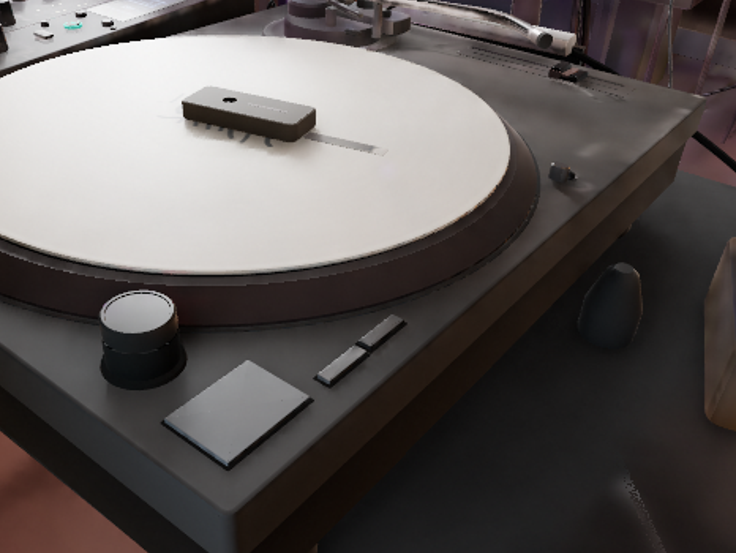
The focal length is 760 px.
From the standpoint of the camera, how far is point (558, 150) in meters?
0.43

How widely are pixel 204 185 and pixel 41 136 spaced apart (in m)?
0.10

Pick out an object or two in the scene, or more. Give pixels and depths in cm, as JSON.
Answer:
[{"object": "dark rounded cone", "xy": [613, 296], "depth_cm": 42.6}, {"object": "dark rectangular block", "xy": [207, 98], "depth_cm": 40.2}, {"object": "white record", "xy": [101, 135], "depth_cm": 38.1}, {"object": "dark turntable", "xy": [266, 378], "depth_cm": 25.7}]

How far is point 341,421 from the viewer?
24.7 cm

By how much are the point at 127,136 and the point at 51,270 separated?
0.12 m

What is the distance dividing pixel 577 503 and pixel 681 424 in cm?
8.3

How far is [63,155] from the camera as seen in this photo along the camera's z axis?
0.36 meters

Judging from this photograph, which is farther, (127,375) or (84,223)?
(84,223)

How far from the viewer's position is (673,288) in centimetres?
49.3

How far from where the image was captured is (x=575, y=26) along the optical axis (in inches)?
24.58

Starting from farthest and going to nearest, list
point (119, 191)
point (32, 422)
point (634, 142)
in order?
point (634, 142) > point (119, 191) > point (32, 422)

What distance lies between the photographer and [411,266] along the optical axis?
1.014 feet

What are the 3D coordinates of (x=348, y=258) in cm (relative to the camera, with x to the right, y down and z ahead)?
(-0.8, -0.7, 30.0)

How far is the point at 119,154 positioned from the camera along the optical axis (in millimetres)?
365

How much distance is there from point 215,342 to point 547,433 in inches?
7.49

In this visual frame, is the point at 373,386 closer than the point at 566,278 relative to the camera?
Yes

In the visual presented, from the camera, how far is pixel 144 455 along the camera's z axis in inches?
8.98

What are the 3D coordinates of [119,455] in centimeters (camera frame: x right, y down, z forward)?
(-7.9, 5.7, 23.8)
